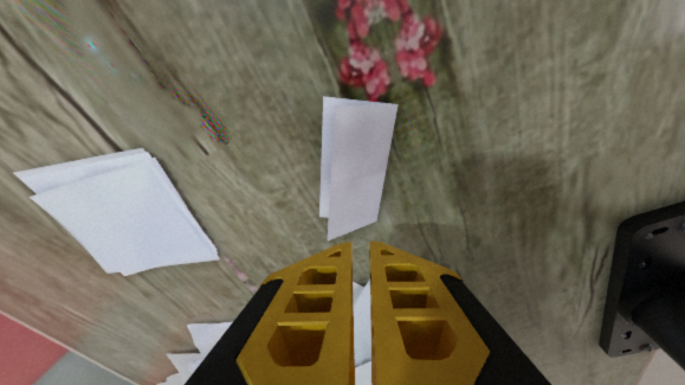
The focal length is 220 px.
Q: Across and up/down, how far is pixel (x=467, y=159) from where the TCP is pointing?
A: right by 6.9 centimeters; up by 1.4 centimeters
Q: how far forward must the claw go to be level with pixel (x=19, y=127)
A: 5.7 centimeters
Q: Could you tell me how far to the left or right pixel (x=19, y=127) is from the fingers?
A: left by 19.6 centimeters
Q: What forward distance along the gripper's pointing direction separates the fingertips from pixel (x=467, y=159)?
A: 6.1 centimeters
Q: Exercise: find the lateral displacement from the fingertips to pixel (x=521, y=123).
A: right by 9.5 centimeters
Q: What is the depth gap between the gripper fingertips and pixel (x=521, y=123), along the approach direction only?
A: 6.2 centimeters
